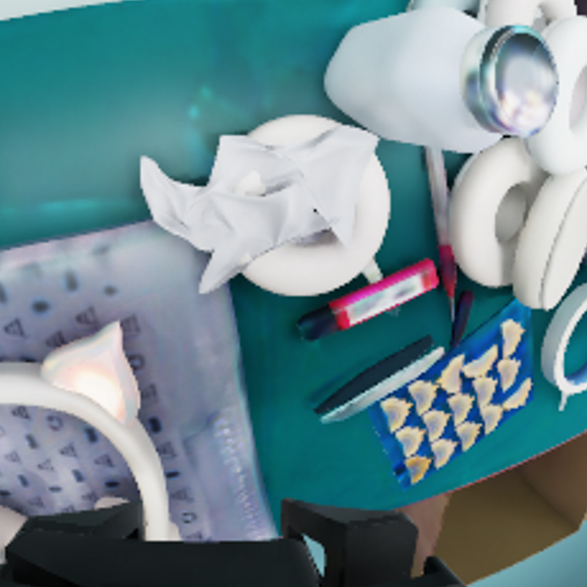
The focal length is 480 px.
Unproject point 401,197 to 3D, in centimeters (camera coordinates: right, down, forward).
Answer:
(6.6, -5.5, 27.8)

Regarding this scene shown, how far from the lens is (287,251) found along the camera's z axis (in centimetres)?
24.4

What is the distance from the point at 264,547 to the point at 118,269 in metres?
0.168

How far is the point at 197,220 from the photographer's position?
227 millimetres

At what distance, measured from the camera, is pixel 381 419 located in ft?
1.082

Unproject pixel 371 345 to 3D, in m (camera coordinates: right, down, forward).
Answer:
(0.050, 0.034, 0.307)

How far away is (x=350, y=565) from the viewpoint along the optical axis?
11.3 cm

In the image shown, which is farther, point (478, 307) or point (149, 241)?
point (478, 307)

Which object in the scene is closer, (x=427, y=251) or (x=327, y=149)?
(x=327, y=149)

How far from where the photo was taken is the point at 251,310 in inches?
10.88

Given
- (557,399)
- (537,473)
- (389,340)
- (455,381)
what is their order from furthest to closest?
(537,473)
(557,399)
(455,381)
(389,340)

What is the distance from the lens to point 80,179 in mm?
226

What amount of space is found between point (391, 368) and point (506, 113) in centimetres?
19.5

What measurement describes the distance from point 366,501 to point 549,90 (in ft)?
1.033

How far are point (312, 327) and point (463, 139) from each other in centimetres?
13.7

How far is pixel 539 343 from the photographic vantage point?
355 mm

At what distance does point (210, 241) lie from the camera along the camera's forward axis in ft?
0.753
